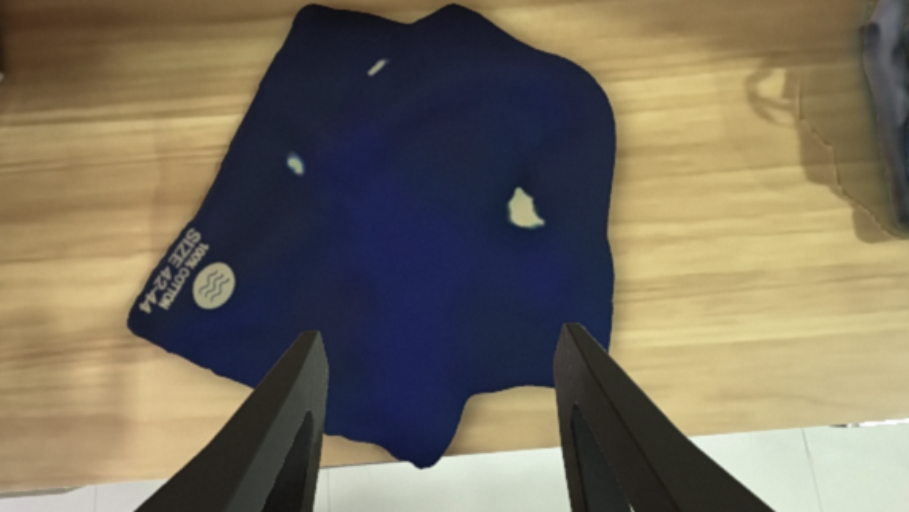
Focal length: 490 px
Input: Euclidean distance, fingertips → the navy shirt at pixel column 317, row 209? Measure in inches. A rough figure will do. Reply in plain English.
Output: Distance from the claw tips to the navy shirt at pixel column 317, row 209 is estimated at 9 in.
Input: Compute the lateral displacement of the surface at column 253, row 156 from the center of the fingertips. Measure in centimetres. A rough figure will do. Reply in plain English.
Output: The left/right gap between the gripper fingers and the surface at column 253, row 156 measures 12 cm left.
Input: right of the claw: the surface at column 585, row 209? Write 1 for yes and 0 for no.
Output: 1
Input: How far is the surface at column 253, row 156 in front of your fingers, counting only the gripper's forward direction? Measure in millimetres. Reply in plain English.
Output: The surface at column 253, row 156 lies ahead of the gripper tips, along the gripper axis, by 226 mm.
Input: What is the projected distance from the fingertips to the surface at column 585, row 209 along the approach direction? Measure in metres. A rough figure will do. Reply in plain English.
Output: The approach-axis offset between the TCP and the surface at column 585, row 209 is 0.19 m.
